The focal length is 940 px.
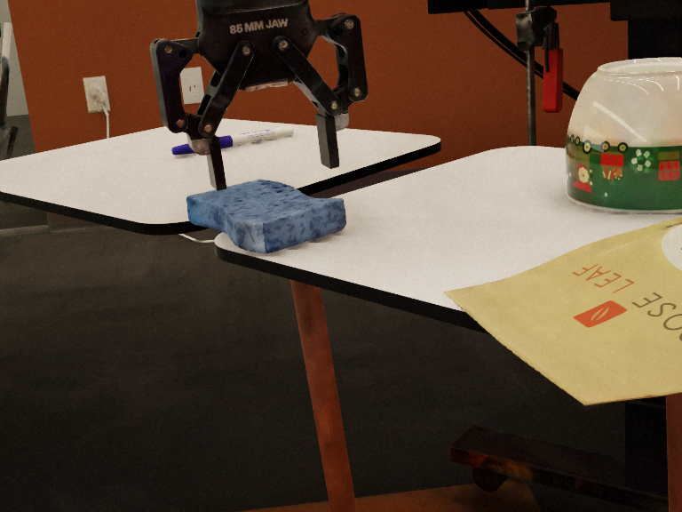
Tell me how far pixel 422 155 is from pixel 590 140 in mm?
276

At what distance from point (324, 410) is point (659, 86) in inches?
25.37

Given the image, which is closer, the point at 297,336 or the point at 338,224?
the point at 338,224

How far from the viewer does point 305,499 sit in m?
1.482

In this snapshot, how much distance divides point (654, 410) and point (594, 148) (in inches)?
25.90

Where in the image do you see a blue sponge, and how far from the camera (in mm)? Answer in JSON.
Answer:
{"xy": [236, 209], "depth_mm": 641}

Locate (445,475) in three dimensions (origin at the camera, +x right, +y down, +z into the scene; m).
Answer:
(0.169, 0.354, 1.514)

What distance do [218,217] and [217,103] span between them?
3.36 inches

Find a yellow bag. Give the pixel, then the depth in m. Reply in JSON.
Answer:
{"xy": [610, 339], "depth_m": 0.412}

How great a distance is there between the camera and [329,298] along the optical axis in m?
2.349

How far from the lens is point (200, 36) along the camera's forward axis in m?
0.611

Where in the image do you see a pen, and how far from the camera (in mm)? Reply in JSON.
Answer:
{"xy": [252, 135], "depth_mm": 988}

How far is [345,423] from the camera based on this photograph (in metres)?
1.711

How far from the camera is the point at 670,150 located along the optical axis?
602mm

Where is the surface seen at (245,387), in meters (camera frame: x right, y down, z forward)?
(-0.193, 0.265, 1.895)

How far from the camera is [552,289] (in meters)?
0.484

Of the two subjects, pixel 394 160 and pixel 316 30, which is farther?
pixel 394 160

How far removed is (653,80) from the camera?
607 millimetres

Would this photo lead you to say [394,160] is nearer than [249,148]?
Yes

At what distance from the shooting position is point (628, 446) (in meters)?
1.221
